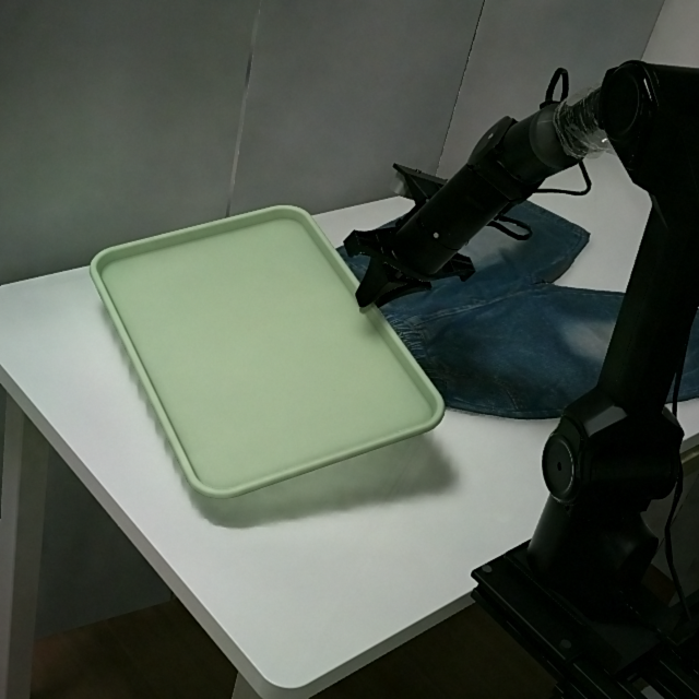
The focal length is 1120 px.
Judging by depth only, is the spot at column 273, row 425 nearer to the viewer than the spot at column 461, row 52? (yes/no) Yes
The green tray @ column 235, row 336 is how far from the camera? 4 ft
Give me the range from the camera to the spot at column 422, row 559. 3 ft
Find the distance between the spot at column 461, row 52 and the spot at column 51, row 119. 2 ft
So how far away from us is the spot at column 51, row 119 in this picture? 4 ft
